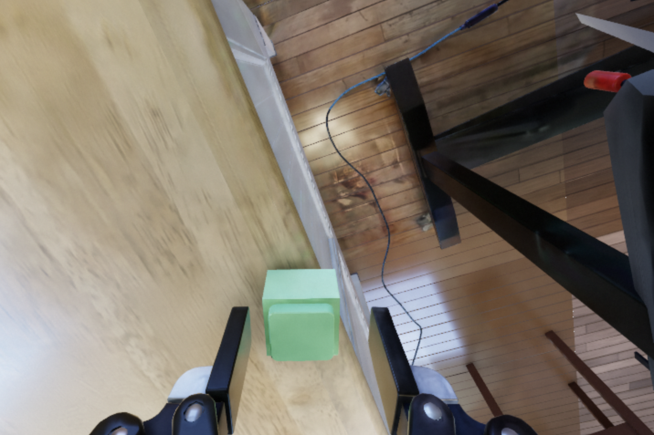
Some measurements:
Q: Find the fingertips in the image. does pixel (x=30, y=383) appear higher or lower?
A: Lower
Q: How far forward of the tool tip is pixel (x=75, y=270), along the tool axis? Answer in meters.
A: Around 0.012 meters
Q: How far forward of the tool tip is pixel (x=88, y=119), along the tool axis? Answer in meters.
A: Around 0.011 meters
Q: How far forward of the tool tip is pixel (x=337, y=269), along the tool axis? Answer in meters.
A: Around 0.352 meters
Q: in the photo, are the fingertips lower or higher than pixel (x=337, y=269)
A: Lower
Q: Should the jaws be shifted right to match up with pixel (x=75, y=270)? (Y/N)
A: N
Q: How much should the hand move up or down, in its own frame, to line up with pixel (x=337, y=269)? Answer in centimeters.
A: Down 23.2 centimeters
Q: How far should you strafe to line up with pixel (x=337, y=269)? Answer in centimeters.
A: Right 6.1 centimeters
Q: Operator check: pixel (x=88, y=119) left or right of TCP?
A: Left
